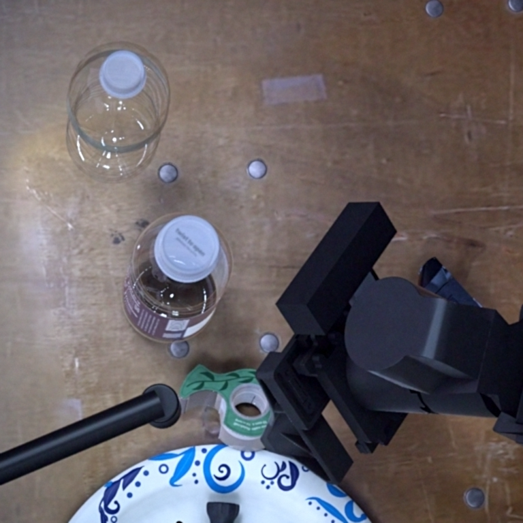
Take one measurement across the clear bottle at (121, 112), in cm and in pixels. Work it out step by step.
Physical size ≈ 6.5 cm
Edge pixels: (66, 101), (165, 122)
Apparent size = √((165 − 66)² + (122 − 101)²) = 101 px
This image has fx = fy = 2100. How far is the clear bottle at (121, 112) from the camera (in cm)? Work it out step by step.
Depth = focal length × physical size / apparent size = 2100 × 6.5 / 101 = 135.1 cm
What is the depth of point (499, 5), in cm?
154.8
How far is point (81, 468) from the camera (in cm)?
143.8
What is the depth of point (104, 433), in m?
0.835
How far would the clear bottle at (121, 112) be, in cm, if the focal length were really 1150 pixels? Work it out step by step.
Depth = focal length × physical size / apparent size = 1150 × 6.5 / 101 = 74.0 cm
